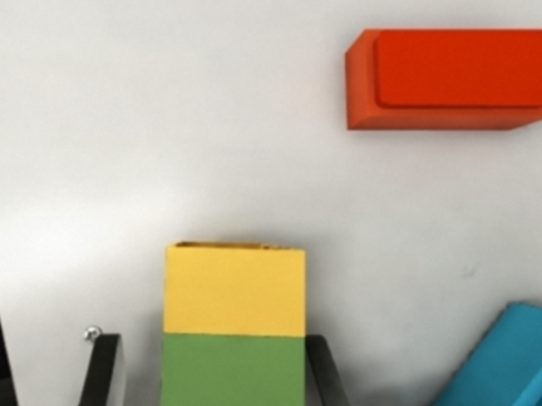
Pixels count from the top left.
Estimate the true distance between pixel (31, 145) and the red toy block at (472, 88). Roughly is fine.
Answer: roughly 16cm
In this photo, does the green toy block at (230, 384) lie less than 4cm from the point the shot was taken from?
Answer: nope
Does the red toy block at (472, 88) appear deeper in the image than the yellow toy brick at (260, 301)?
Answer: yep
